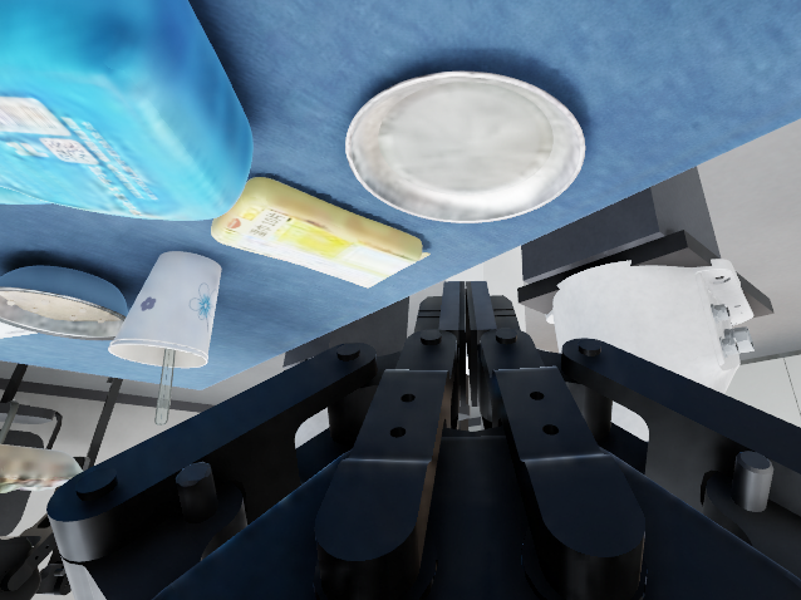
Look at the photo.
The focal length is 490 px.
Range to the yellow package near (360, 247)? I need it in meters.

0.373

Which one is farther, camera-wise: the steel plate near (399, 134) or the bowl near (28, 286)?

bowl

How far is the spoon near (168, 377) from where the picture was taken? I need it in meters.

0.431

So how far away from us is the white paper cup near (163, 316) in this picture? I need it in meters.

0.395

